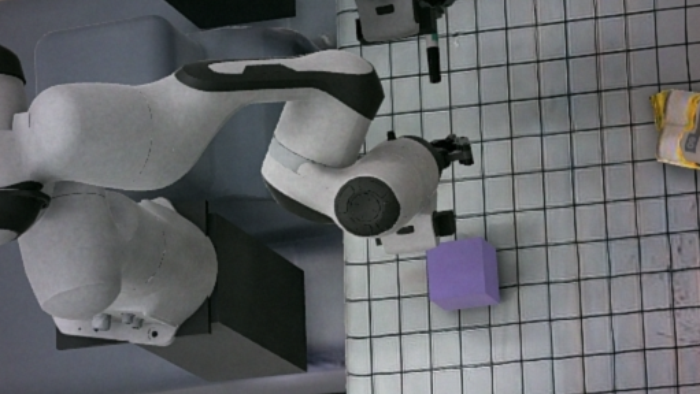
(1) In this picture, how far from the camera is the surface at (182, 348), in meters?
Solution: 4.12 m
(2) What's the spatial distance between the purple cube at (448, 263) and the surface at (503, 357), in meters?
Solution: 0.13 m
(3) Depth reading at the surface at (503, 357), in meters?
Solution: 3.86 m
